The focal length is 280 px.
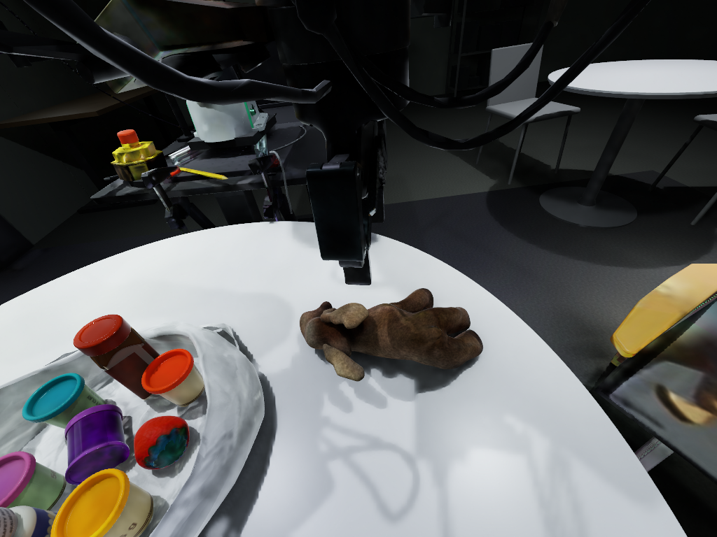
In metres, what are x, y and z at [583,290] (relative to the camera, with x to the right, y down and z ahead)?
(1.057, 0.104, 1.320)

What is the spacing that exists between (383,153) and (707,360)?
92.7 centimetres

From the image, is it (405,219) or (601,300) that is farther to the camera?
(405,219)

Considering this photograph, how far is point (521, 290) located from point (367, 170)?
1412 mm

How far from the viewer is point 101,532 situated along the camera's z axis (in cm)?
20.9

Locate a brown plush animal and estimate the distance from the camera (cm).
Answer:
(384,331), 31.1 cm

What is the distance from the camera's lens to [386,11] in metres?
0.131

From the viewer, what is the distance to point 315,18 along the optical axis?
0.341ft

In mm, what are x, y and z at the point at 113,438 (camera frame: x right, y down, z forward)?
(-244, 170, 281)

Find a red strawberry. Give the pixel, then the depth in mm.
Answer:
(161, 445), 267 mm

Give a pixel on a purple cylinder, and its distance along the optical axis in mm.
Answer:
(105, 431), 281 mm

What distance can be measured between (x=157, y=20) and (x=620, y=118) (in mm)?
2118

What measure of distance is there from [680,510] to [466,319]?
1.016 m

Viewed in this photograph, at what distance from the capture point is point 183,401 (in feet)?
1.055

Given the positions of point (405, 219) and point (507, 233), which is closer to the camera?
point (507, 233)

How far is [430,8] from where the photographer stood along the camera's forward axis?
0.429 meters

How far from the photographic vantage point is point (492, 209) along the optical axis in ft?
6.227

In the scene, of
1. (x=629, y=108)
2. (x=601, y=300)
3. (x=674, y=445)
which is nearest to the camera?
(x=674, y=445)

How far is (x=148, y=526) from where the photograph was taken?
25.3 cm

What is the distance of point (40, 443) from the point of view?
1.022 feet
